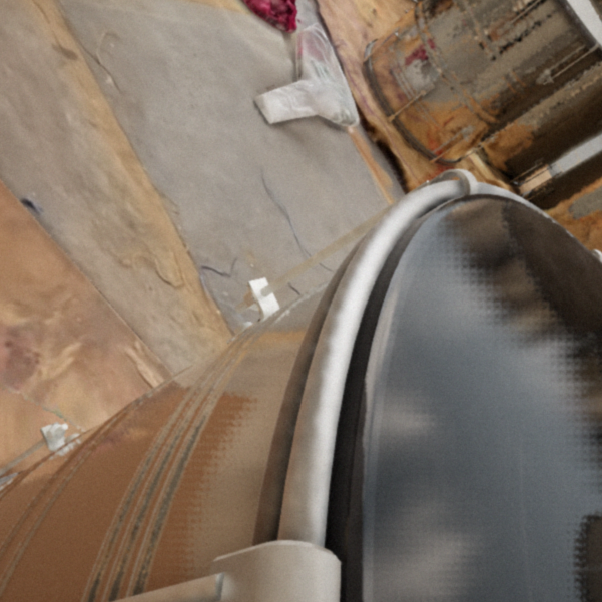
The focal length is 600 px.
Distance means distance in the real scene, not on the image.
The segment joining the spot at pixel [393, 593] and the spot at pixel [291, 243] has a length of 86.7 cm.
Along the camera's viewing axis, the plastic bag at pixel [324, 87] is 119.6 cm out.
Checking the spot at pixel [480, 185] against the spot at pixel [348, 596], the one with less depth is the spot at pixel [348, 596].
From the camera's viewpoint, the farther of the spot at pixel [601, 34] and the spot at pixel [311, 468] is the spot at pixel [601, 34].
